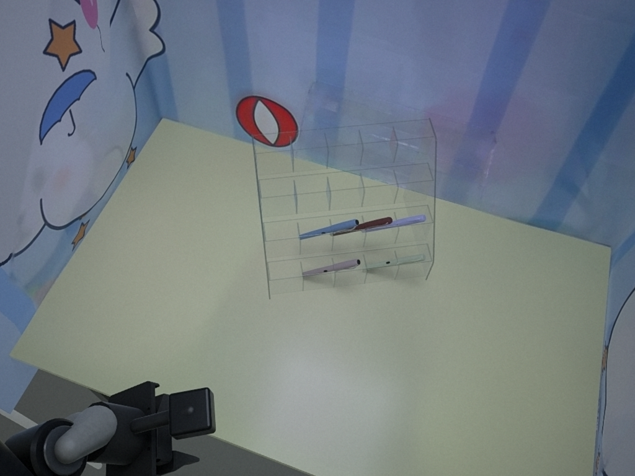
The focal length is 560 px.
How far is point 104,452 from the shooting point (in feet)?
1.764

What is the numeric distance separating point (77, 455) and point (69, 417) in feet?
0.246

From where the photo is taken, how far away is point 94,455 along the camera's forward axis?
1.774 ft

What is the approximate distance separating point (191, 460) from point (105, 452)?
0.117m

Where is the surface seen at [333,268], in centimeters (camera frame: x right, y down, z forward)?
(3.1, 5.6, 104.5)

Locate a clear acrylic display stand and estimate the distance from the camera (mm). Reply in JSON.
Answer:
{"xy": [323, 186], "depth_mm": 1039}

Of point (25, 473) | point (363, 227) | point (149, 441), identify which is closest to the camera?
point (25, 473)

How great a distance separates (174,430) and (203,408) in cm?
3.2

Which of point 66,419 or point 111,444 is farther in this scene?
point 111,444

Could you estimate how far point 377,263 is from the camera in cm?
109.1

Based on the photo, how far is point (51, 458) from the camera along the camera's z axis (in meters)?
0.474

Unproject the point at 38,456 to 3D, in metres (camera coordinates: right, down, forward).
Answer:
(-0.232, 0.182, 0.469)

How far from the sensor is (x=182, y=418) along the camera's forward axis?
543 mm

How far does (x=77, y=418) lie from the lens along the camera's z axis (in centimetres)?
52.2

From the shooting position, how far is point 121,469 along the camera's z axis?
57.7cm

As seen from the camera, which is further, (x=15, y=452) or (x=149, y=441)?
(x=149, y=441)

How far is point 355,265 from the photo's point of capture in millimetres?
1016

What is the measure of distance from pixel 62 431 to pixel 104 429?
0.135 feet
